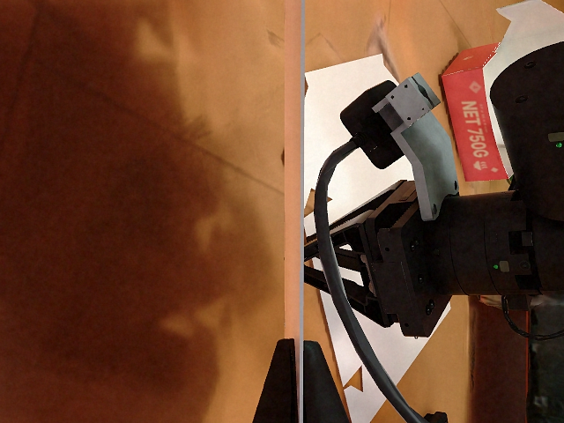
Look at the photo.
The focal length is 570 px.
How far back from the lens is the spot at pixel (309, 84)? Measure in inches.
Approximately 20.9 in.
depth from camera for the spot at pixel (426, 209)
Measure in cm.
Maybe 30.4 cm.
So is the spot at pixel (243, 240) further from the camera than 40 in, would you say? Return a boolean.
False
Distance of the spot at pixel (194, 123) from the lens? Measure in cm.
I'd estimate 41.4 cm.
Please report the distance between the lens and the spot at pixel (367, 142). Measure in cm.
30.1 cm, roughly.
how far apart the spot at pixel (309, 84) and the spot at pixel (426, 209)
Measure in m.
Just about 0.259 m.
